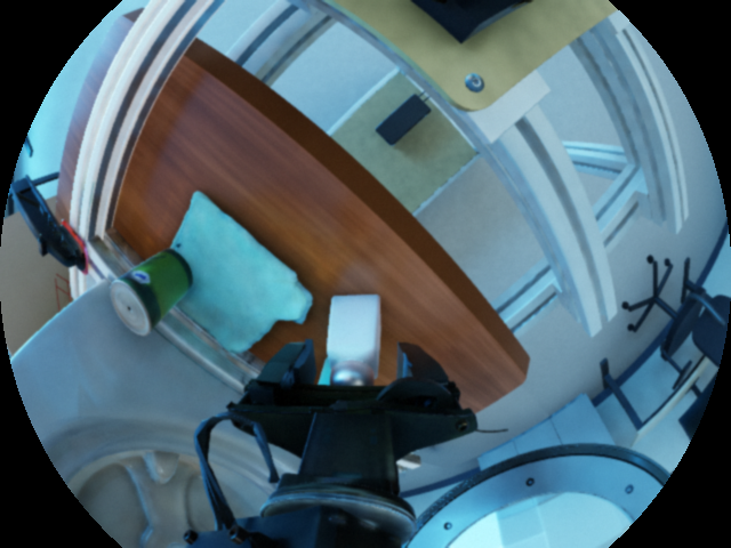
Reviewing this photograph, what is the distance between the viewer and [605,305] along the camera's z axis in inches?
5.65

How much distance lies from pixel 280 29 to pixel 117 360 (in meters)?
0.268

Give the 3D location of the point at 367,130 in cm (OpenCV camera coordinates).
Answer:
(0.5, -41.2, 64.6)

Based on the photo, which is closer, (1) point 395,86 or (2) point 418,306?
(2) point 418,306

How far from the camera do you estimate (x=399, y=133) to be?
0.615m

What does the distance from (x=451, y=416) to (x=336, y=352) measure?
0.249 feet

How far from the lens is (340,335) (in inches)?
5.86

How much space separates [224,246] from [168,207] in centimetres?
6.7

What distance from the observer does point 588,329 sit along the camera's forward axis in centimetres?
15.7

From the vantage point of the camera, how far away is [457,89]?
3.14 inches

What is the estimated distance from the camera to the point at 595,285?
14.8 cm

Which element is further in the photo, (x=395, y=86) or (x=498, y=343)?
(x=395, y=86)

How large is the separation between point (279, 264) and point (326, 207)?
50 millimetres

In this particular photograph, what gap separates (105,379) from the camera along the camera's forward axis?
9.7 centimetres

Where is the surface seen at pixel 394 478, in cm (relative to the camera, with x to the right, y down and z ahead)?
(0.8, 5.4, 5.1)

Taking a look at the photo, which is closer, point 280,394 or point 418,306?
point 280,394

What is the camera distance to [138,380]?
120mm
